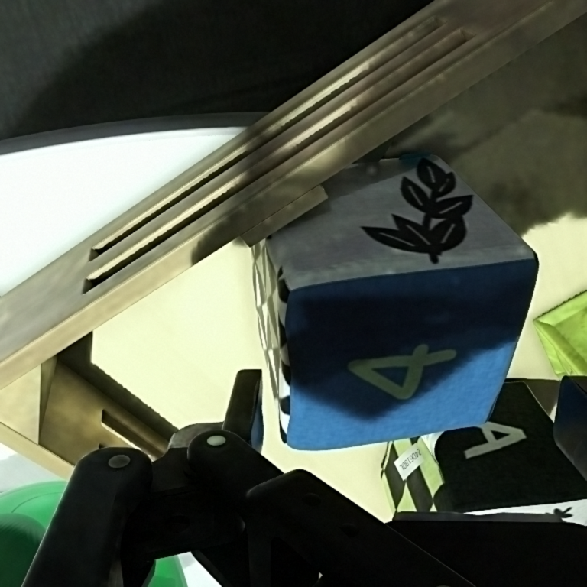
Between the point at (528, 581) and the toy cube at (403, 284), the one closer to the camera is the point at (528, 581).
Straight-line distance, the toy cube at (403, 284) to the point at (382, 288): 6 millimetres.
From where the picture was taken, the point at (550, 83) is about 219 millimetres away.
